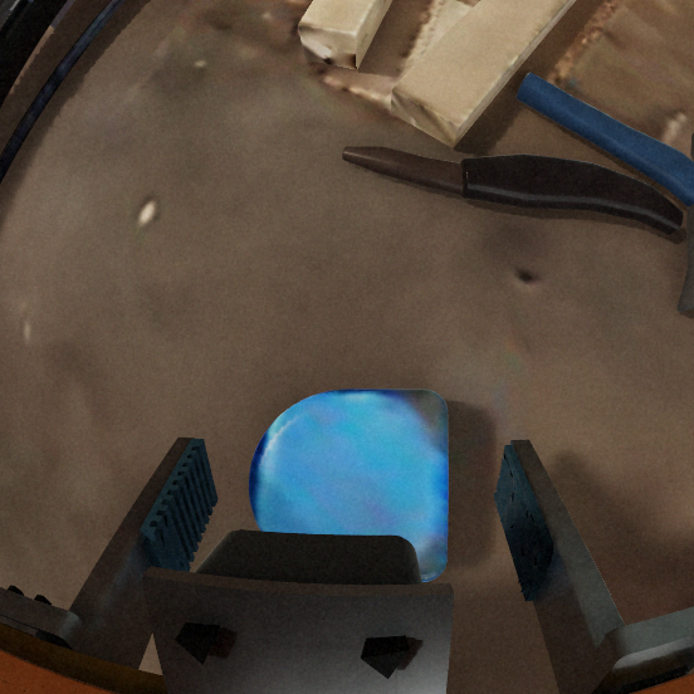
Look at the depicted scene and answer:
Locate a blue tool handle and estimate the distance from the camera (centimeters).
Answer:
(677, 176), 16.1 centimeters

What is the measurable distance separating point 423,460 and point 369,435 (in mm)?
19

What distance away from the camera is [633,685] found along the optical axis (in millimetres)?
56

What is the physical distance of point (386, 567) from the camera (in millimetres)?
41

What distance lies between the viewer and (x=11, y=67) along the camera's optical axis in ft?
0.574

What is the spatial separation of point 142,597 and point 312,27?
218 millimetres

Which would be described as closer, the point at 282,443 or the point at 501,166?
the point at 282,443

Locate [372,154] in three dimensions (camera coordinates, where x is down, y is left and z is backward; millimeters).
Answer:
(-80, -10, -176)

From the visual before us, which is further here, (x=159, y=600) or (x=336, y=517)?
(x=336, y=517)

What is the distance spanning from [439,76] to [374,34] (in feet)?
0.176

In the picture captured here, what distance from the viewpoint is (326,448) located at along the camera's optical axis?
13.8cm

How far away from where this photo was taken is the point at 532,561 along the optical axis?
9.3cm

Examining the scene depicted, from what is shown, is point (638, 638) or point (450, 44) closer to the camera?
point (638, 638)

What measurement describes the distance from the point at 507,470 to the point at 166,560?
0.309 feet

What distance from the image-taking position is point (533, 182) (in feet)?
0.535

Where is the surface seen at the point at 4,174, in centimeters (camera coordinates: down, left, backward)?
(-9.7, 19.7, -19.4)

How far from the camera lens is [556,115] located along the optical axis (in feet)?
0.568

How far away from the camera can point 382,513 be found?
0.442 ft
